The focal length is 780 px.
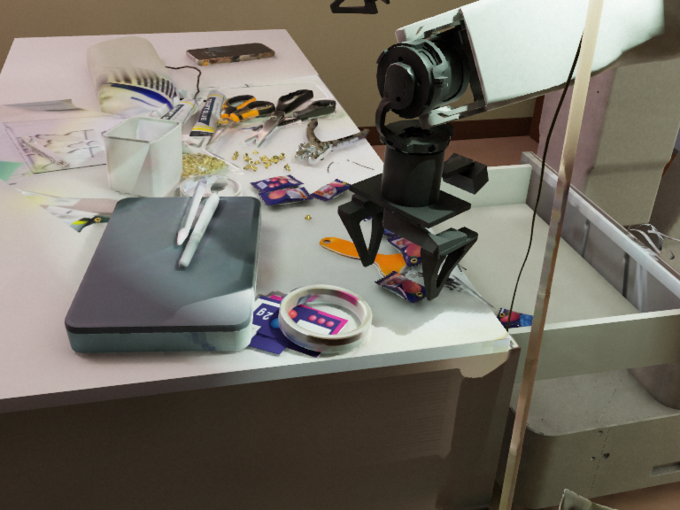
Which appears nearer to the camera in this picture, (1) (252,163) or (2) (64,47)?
(1) (252,163)

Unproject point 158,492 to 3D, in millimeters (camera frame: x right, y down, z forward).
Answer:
(-182, 238, 770)

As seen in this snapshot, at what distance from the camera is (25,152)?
1.113 metres

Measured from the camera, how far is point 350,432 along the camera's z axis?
2.600ft

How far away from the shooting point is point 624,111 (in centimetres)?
126.6

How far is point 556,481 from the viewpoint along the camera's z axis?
1.447 m

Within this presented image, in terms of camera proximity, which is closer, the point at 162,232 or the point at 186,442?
the point at 186,442

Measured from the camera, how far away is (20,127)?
1194 mm

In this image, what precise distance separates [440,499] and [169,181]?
0.525m

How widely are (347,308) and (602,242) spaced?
434 millimetres

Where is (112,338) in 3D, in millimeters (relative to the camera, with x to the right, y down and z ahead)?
(-211, 78, 713)

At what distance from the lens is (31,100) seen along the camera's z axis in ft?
4.294

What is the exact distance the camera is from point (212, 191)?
3.111 feet

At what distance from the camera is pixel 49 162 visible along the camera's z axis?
1.087 m

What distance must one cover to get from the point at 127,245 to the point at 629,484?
3.718ft

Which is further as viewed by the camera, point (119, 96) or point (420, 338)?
point (119, 96)

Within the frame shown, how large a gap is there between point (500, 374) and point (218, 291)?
300mm
